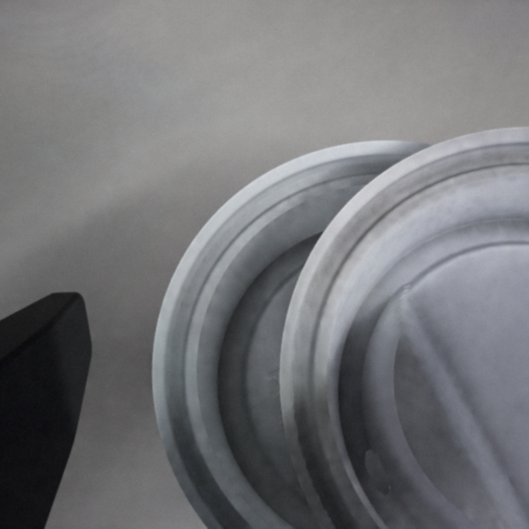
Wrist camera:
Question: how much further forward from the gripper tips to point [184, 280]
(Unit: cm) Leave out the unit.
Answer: 3.7

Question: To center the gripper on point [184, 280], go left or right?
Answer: left

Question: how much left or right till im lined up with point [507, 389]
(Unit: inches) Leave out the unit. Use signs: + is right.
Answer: 1.2

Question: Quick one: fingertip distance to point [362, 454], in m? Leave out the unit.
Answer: 0.036

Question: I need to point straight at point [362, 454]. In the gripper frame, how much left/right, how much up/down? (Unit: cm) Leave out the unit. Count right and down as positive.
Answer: 0.3, 3.4

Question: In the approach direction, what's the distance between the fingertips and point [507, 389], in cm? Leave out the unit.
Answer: 1.7

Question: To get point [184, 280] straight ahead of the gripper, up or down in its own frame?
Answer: down

